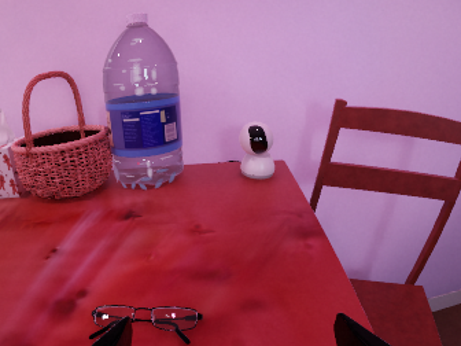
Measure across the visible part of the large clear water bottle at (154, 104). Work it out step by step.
Real size: about 15.5 cm
Edges: (105, 108), (181, 103)
Size in the image = sqrt((181 - 105)^2 + (108 - 103)^2) = 76 px
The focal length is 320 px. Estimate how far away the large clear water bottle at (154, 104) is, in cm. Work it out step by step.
Depth = focal length * real size / size in the image = 320 * 15.5 / 76 = 65.3 cm
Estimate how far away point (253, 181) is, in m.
0.684
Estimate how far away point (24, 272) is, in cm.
41.4
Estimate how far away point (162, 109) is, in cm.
60.3
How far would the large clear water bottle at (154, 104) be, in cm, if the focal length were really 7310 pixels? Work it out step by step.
Depth = focal length * real size / size in the image = 7310 * 15.5 / 76 = 1490.9 cm
